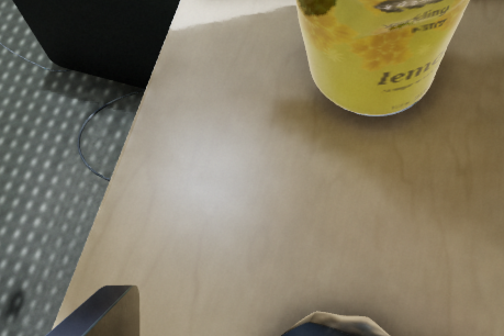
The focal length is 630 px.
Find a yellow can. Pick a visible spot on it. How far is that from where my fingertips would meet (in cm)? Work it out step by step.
Where the fingertips would meet: pixel (366, 319), depth: about 13.0 cm
Yellow can: pixel (366, 11), depth: about 25.0 cm
Forward = object depth - fingertip depth = 25.0 - 13.0 = 12.0 cm
Right of the fingertips: about 1.0 cm
Down from the fingertips: about -8.8 cm
Straight-line distance = sqrt(forward^2 + right^2 + down^2) = sqrt(12.0^2 + 1.0^2 + (-8.8)^2) = 14.9 cm
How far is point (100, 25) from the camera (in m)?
1.069
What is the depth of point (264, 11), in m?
0.360
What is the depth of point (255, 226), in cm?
30.3
